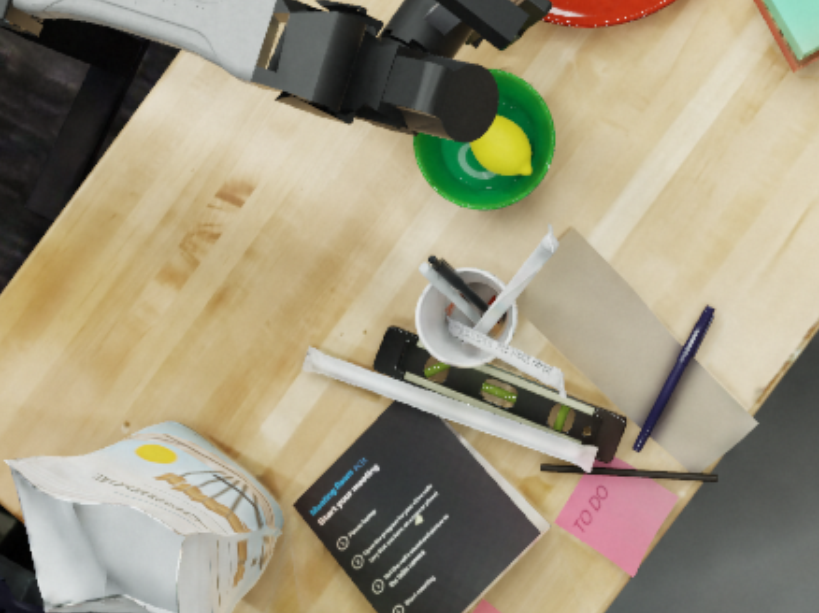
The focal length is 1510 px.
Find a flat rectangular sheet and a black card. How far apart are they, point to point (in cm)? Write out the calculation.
Flat rectangular sheet: pixel (588, 285), depth: about 129.5 cm
Black card: pixel (406, 541), depth: about 126.8 cm
Gap across the image: about 26.4 cm
Depth gap = 129.5 - 126.8 = 2.7 cm
Distance = sqrt(gap across the image^2 + depth gap^2) = sqrt(26.4^2 + 2.7^2) = 26.5 cm
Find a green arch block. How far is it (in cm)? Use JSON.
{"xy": [812, 4], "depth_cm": 121.4}
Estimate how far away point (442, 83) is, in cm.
105.2
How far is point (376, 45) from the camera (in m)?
1.09
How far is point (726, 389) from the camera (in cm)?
127.6
